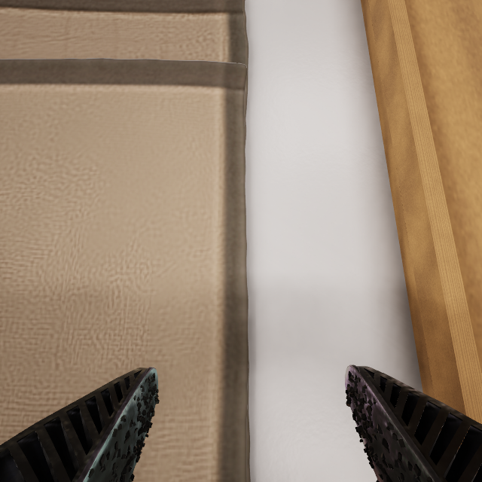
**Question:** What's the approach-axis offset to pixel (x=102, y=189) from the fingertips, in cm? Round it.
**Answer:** Estimated 8 cm.

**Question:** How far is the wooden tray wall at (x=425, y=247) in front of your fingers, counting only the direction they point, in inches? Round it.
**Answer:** About 2 in along the axis.

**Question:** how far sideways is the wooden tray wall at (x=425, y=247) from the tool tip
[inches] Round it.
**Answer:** 3 in right.

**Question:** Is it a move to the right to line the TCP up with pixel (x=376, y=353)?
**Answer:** yes

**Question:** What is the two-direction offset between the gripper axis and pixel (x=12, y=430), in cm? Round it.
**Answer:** Shift 9 cm left and 5 cm down.

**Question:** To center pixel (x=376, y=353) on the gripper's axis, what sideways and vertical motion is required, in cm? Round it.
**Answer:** Move 6 cm right and 3 cm down.

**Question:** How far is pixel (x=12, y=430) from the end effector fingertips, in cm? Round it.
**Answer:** 11 cm.

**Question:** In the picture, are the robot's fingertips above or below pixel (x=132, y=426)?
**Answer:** The robot's fingertips appear above pixel (x=132, y=426) in the picture.

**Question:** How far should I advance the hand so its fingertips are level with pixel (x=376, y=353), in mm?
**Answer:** About 35 mm along the axis.

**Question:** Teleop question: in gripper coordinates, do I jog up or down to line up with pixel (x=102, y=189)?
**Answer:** The gripper should go up.

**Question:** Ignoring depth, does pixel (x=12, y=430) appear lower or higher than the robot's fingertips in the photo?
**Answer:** Pixel (x=12, y=430) is lower in the photo.

